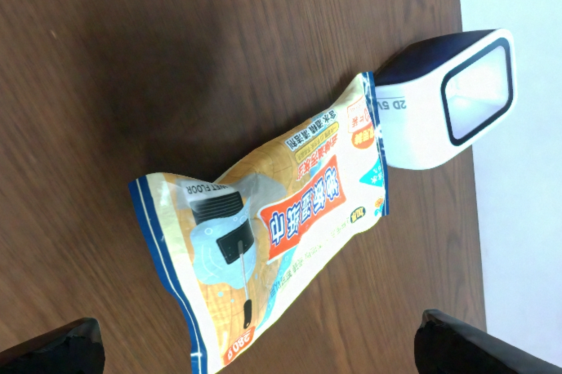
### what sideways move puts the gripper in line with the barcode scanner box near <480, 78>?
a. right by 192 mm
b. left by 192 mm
a

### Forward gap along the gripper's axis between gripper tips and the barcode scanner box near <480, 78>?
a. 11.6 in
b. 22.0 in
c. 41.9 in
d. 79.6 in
a

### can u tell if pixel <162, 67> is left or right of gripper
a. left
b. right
a

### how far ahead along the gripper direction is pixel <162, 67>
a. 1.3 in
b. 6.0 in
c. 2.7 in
b

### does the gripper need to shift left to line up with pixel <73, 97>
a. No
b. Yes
b

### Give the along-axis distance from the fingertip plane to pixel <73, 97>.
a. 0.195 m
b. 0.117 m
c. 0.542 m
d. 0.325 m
b

